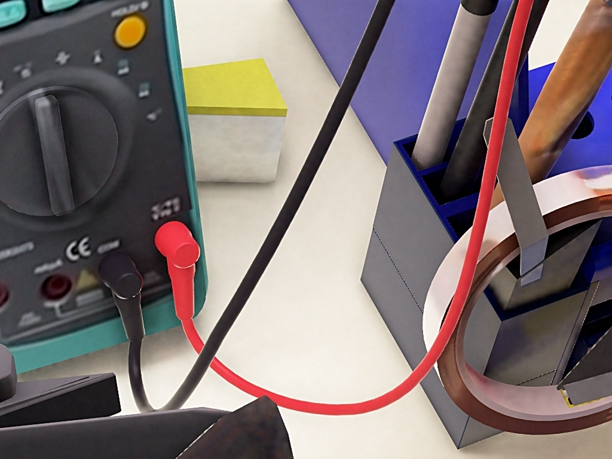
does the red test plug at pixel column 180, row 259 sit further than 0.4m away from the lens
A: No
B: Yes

B

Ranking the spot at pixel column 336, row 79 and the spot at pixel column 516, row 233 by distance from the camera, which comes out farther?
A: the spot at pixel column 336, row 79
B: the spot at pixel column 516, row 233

A

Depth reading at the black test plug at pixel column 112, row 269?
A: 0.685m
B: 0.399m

A

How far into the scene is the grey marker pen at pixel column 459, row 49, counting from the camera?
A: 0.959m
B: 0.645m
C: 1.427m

B

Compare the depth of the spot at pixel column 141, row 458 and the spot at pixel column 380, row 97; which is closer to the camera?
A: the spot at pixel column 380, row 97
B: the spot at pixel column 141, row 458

B

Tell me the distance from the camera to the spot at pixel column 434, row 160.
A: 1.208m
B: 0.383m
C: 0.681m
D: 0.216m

C

